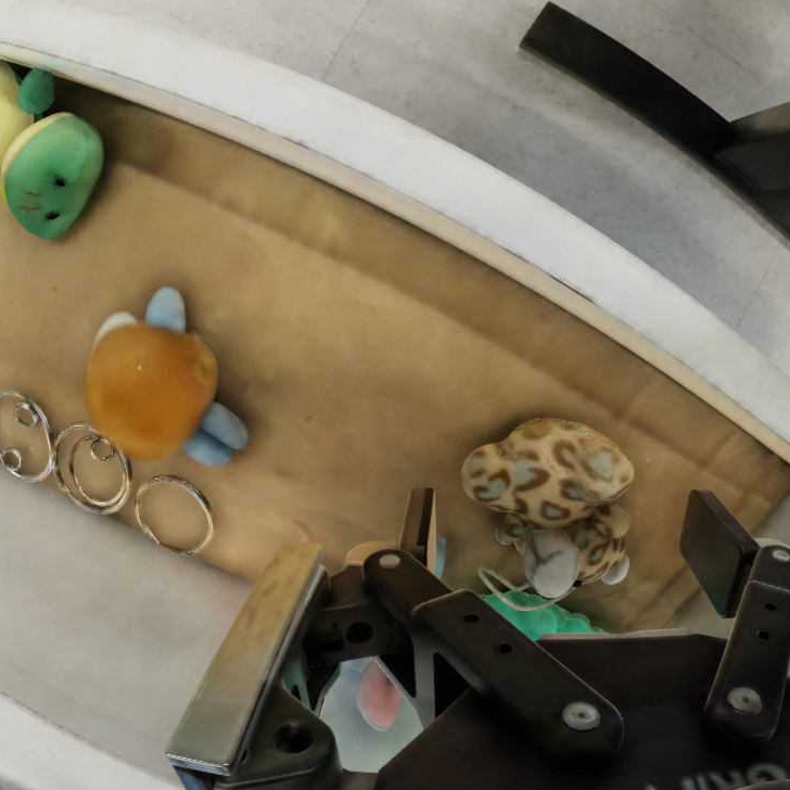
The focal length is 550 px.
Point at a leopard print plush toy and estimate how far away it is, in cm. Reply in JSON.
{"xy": [581, 468], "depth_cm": 15.0}
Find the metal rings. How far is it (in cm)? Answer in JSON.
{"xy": [34, 409], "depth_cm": 16.1}
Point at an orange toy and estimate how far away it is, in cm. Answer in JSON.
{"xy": [124, 385], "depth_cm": 13.9}
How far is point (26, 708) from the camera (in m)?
0.11
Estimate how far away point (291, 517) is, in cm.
19.8
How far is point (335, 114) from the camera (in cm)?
7.7
